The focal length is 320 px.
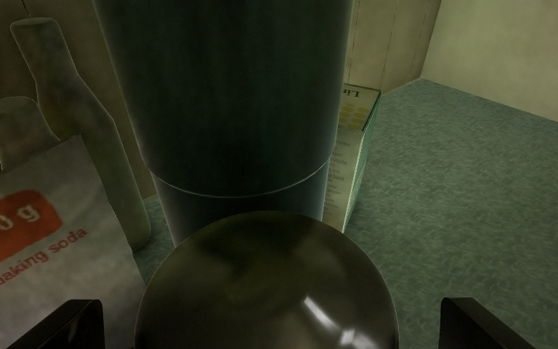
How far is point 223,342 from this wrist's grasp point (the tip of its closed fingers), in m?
0.023

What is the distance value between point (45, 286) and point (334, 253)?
0.136 metres

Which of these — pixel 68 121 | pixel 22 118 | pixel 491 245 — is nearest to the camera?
pixel 22 118

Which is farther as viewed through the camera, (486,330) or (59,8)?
(59,8)

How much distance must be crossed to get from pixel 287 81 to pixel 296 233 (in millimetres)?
44

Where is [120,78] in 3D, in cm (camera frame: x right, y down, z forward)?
(-5.0, -3.0, 10.2)

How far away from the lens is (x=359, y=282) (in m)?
0.084

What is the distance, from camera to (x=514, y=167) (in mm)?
353

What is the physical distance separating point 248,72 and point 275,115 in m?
0.016

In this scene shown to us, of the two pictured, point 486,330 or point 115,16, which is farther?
point 115,16

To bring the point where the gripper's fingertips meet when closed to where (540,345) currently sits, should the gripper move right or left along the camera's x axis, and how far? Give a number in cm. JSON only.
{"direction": "right", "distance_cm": 16.8}

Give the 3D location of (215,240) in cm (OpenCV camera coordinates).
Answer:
(-1.9, 1.9, 9.4)

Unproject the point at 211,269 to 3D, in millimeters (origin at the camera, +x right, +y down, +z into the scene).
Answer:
(-17, 24, 83)

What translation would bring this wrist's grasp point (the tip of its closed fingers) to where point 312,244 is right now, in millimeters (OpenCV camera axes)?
(11, -18, 2)

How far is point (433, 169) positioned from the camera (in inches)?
13.78

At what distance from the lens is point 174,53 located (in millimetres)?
84

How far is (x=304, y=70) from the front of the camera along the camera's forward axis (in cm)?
9.4

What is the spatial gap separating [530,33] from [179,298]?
21.11 inches

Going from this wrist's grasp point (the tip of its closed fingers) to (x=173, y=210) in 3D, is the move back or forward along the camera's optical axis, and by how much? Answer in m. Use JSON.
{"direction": "forward", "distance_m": 0.043}

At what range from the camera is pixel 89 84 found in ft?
0.769

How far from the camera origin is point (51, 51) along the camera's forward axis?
0.171m

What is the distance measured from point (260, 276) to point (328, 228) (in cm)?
3.2

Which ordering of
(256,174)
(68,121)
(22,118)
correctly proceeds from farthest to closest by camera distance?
1. (68,121)
2. (22,118)
3. (256,174)

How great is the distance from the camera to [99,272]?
6.26 inches

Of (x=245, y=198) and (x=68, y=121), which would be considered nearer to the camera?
(x=245, y=198)

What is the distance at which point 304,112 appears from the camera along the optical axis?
0.102m

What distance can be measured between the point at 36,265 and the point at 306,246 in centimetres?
12.4
